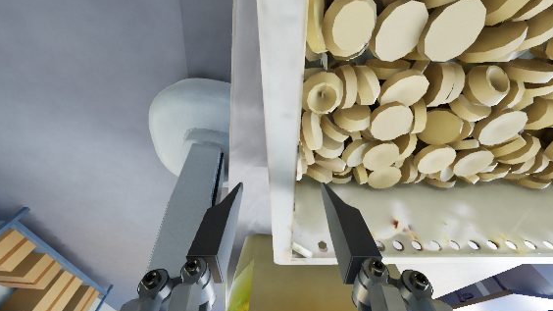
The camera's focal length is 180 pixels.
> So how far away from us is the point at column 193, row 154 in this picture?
712 millimeters.
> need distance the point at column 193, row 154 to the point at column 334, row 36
686 millimeters.
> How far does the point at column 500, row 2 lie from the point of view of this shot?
124 millimeters.
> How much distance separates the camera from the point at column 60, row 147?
1223 millimeters.
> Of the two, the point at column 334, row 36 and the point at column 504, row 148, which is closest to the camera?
The point at column 334, row 36.
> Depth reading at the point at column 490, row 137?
181 millimeters.
